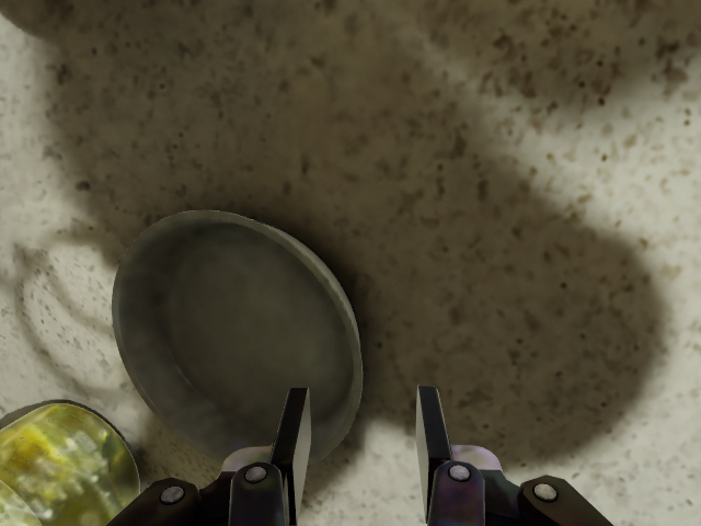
**Can you estimate how far point (x=561, y=298) is from the shallow bowl near (x=228, y=322)?**
Approximately 6.3 inches

**Estimate how far point (x=642, y=38) lies from point (x=400, y=493) in the physical scene.**
Approximately 9.1 inches

**What's the camera depth reading for the shallow bowl near (x=228, y=322)?**
Approximately 10.5 inches

**From the camera, how far is point (x=561, y=298)?**
Approximately 8.1 inches

**Quick one: depth of point (x=400, y=493)?**
Approximately 10.5 inches

**checking depth order, point (x=124, y=396) or point (x=583, y=519) nearer the camera?**
Point (x=583, y=519)

**Would you say point (x=43, y=124) lies more than 6 inches from where the camera is?**
Yep

